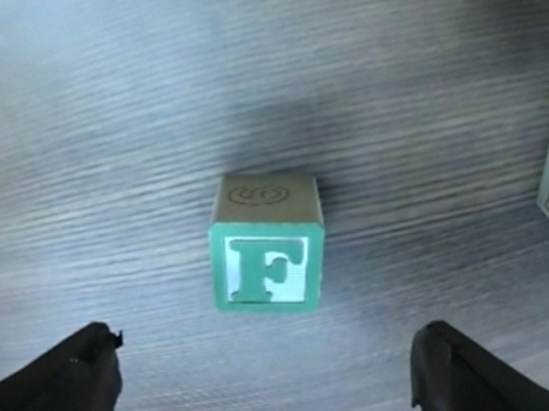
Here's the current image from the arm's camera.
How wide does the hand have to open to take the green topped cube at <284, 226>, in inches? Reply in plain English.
The green topped cube at <284, 226> is approximately 1.2 in in width.
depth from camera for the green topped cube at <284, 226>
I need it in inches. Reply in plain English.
Looking through the camera, the green topped cube at <284, 226> is about 4.7 in away.
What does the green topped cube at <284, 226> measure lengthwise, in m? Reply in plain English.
From one end to the other, the green topped cube at <284, 226> is roughly 0.042 m.
